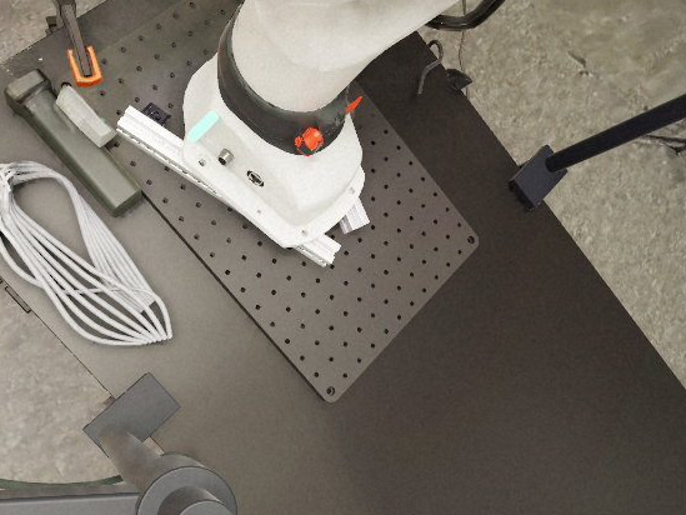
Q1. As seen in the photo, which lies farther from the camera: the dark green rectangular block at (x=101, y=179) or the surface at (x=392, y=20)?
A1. The dark green rectangular block at (x=101, y=179)

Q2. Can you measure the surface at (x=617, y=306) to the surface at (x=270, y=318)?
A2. Roughly 54.1cm

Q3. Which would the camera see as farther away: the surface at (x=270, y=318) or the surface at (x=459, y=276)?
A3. The surface at (x=459, y=276)

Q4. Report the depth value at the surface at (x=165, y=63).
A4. Roughly 67.3cm

